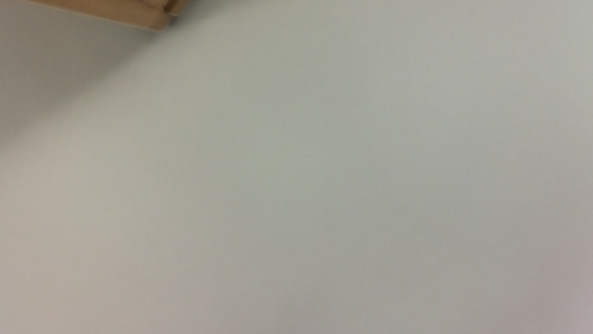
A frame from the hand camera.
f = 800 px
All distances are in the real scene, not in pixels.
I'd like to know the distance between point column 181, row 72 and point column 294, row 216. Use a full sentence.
distance from point column 181, row 72 to point column 294, row 216 is roughly 8.9 centimeters
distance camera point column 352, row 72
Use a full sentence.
As far as I can tell, point column 352, row 72 is 37.3 centimeters from the camera.
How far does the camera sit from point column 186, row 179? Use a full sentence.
The depth of point column 186, row 179 is 39.5 centimeters.
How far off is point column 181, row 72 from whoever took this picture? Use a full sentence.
The camera is separated from point column 181, row 72 by 39.1 centimeters.
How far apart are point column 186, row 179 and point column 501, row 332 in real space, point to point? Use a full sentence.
Measured point to point, point column 186, row 179 and point column 501, row 332 are 16.5 centimeters apart.
